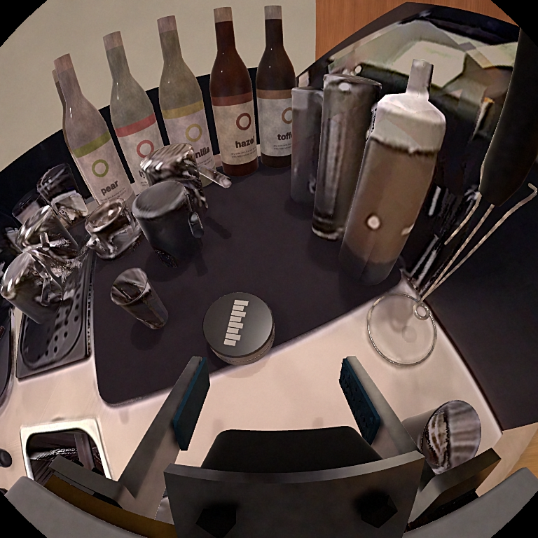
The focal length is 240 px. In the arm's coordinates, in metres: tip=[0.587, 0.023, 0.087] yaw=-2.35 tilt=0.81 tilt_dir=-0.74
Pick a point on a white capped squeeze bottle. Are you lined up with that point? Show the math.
White capped squeeze bottle: at (387, 191)
Where the gripper would land, going straight down: (276, 393)
Gap right in the picture ≈ 0.091 m
Gap up in the picture ≈ 0.120 m
Picture right, in the arm's axes = (cos(yaw), sin(yaw)) = (cos(-2.35), sin(-2.35)) = (-0.703, -0.711)
Picture up, in the arm's axes = (-sin(yaw), cos(yaw)) = (0.711, -0.703)
Move = gap right * picture right + gap up * picture up = 0.091 * (-0.703, -0.711) + 0.120 * (0.711, -0.703) = (0.021, -0.149) m
New position = tip + move = (0.587, 0.023) + (0.021, -0.149) = (0.608, -0.126) m
Distance to move = sqrt(0.021^2 + (-0.149)^2) = 0.150 m
Lined up (within 0.02 m)? 0.150 >= 0.02, so no
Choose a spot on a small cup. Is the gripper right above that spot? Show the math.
Small cup: at (123, 293)
Where the gripper would land, going straight down: (276, 393)
Gap right in the picture ≈ -0.152 m
Gap up in the picture ≈ 0.078 m
Picture right, in the arm's axes = (cos(yaw), sin(yaw)) = (cos(-2.35), sin(-2.35)) = (-0.703, -0.711)
Picture up, in the arm's axes = (-sin(yaw), cos(yaw)) = (0.711, -0.703)
Move = gap right * picture right + gap up * picture up = -0.152 * (-0.703, -0.711) + 0.078 * (0.711, -0.703) = (0.162, 0.053) m
New position = tip + move = (0.587, 0.023) + (0.162, 0.053) = (0.749, 0.076) m
Distance to move = sqrt(0.162^2 + 0.053^2) = 0.170 m
Lined up (within 0.02 m)? 0.170 >= 0.02, so no
